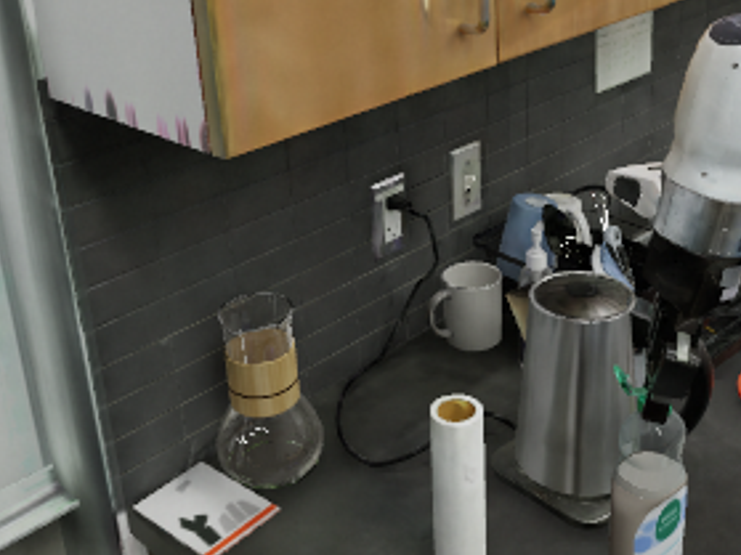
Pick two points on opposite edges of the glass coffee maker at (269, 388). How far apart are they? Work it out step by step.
Actual size: about 22.6 cm
Endpoints: (269, 292), (269, 485)
Size in pixels = 485 - 292 = 193 px
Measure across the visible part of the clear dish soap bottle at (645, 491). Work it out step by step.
Actual size: about 6.7 cm
Endpoints: (611, 490), (684, 493)
Size in pixels = sqrt((684 - 611)^2 + (493 - 490)^2) = 73 px
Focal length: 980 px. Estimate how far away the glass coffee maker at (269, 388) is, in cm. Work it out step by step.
Depth = focal length * actual size / size in pixels = 980 * 22.6 / 193 = 114.8 cm
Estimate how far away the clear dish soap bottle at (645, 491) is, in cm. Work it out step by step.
Depth = focal length * actual size / size in pixels = 980 * 6.7 / 73 = 89.9 cm
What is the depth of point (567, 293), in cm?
108.8
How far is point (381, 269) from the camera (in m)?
1.396
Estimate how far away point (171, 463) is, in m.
1.191
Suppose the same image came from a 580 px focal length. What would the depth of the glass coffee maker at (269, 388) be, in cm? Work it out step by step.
Depth = focal length * actual size / size in pixels = 580 * 22.6 / 193 = 67.9 cm
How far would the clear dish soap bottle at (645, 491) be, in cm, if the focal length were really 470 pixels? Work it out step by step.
Depth = focal length * actual size / size in pixels = 470 * 6.7 / 73 = 43.1 cm
